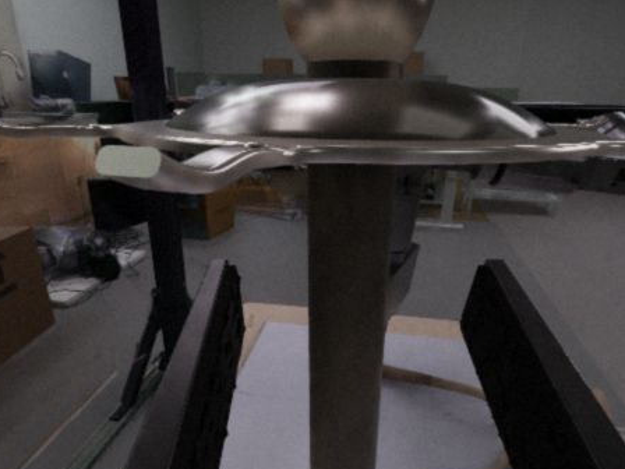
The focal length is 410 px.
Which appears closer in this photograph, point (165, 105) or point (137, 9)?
point (137, 9)

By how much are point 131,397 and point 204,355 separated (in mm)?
1520

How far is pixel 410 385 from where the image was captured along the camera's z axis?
591 millimetres

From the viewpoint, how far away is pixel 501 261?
97 millimetres

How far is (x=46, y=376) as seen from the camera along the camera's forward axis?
1564mm

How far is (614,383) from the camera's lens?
1545 millimetres

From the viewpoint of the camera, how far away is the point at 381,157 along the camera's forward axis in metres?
0.044

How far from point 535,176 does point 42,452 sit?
1490 mm

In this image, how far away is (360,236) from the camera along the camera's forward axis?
85 millimetres

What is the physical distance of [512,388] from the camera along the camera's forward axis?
0.260 feet

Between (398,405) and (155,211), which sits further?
(155,211)

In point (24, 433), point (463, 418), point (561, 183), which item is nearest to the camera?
point (561, 183)

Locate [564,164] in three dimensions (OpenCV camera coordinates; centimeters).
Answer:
(29.7, -8.3, 48.6)

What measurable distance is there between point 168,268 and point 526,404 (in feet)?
4.801

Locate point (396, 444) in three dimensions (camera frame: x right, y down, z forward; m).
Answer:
(0.102, 0.253, 0.490)

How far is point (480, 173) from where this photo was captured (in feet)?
1.669

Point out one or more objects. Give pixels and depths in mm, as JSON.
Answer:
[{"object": "steel utensil stand", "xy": [289, 123], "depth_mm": 54}]

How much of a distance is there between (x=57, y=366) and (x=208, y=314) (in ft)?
6.200
